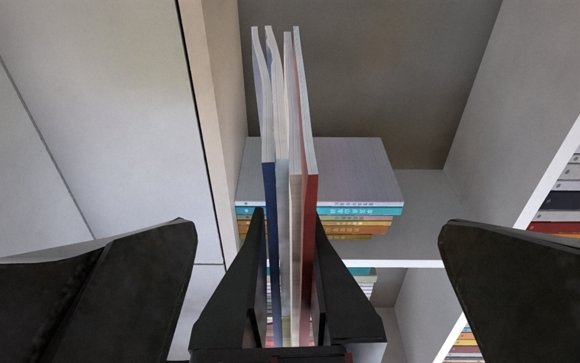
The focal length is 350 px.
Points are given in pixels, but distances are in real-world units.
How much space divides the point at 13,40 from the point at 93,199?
0.19 metres

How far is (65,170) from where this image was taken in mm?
400

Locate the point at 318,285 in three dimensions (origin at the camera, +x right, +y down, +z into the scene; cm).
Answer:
(1.2, 4.6, 15.4)

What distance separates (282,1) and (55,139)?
0.33 m

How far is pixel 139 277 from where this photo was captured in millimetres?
80

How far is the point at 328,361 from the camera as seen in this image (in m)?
0.13

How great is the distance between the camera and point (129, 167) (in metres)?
0.40

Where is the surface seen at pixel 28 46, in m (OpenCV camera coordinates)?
(-0.234, -0.120, 0.312)

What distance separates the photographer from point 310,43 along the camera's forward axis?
1.705 ft

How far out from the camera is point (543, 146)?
404 millimetres

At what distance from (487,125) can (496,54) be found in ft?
0.33

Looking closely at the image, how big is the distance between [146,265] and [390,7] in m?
0.51

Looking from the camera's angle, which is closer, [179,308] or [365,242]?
[179,308]

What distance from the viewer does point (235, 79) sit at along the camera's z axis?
18.69 inches

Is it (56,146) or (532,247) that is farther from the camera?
(56,146)

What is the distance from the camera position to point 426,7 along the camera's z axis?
48.7 centimetres

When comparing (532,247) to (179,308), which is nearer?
(532,247)
